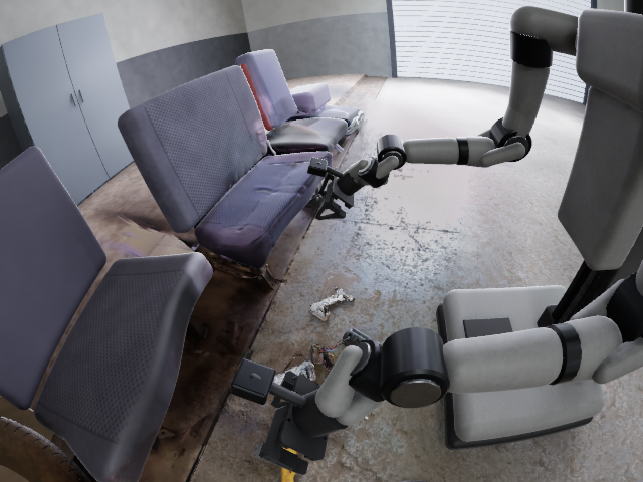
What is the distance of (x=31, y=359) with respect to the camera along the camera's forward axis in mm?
521

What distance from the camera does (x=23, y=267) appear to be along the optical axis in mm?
565

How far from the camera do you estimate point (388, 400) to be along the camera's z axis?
23.9 centimetres

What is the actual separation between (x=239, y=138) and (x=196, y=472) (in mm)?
1433

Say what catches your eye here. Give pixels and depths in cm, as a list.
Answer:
- purple-grey car seat (224, 151): 128.9 cm
- car bench seat (105, 407): 48.2 cm

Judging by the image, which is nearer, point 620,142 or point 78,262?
point 620,142

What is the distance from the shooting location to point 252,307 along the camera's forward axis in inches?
44.72

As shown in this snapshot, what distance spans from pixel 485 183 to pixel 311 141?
1130 mm

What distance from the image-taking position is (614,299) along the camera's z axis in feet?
0.663

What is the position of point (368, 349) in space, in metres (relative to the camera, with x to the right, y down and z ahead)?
(0.048, 0.112, 0.285)

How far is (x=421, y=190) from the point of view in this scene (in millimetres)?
1652

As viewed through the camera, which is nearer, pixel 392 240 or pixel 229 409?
pixel 229 409

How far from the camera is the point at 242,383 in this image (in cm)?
28.2

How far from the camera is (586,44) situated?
23.7 cm

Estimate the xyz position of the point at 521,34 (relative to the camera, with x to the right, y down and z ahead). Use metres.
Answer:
(0.349, -0.360, 0.336)

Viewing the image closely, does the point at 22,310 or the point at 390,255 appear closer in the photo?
the point at 22,310

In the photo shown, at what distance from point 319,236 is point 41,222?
120.5 cm

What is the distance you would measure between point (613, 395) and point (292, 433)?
1.141 meters
